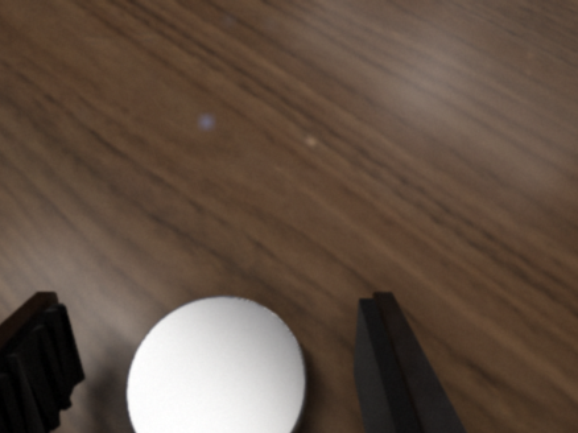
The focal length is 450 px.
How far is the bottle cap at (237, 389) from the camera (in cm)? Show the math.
Real span ≈ 3.7 cm
Edge pixels: (125, 389), (307, 389)
Span in pixels = 307 - 125 = 182 px
Distance from the camera = focal length × real span / span in pixels = 450 × 3.7 / 182 = 9.1 cm
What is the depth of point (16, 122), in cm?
13.8
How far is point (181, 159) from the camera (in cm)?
13.2
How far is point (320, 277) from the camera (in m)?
0.116
